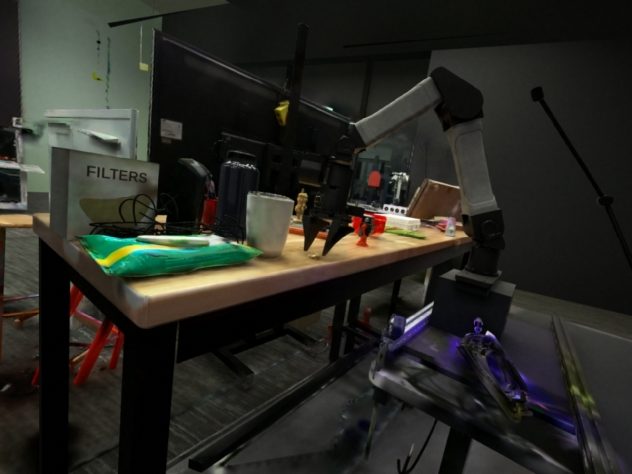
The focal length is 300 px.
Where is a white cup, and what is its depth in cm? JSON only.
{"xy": [269, 207], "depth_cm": 56.1}
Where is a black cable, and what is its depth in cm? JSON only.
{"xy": [135, 200], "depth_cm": 45.1}
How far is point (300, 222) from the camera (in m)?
1.058
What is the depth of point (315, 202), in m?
1.096
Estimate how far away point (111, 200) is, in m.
0.553
